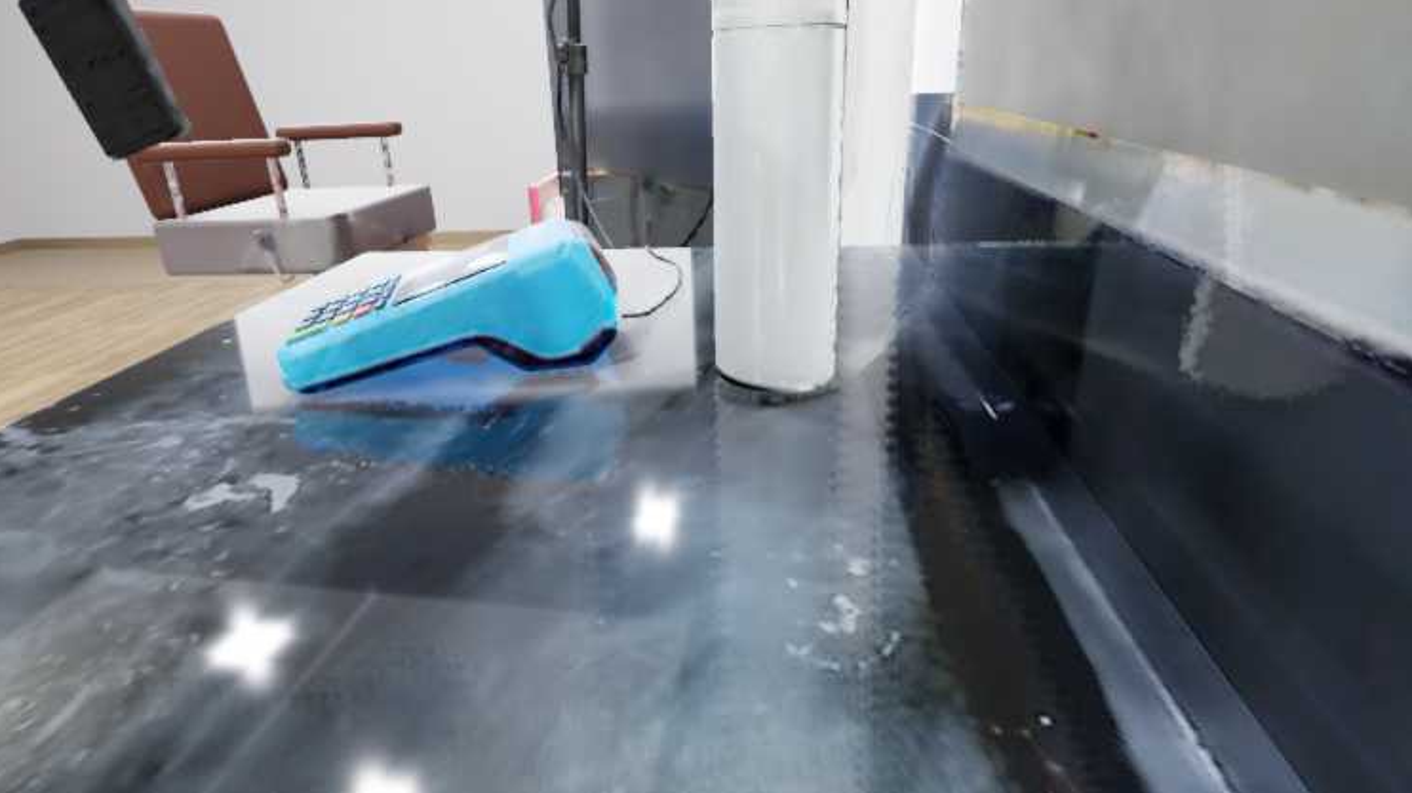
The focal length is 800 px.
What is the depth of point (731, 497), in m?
0.28
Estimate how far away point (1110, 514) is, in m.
0.25
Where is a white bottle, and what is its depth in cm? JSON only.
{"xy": [762, 312], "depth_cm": 33.9}
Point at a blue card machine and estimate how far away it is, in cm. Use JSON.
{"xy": [552, 284], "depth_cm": 37.7}
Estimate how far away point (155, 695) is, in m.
0.20
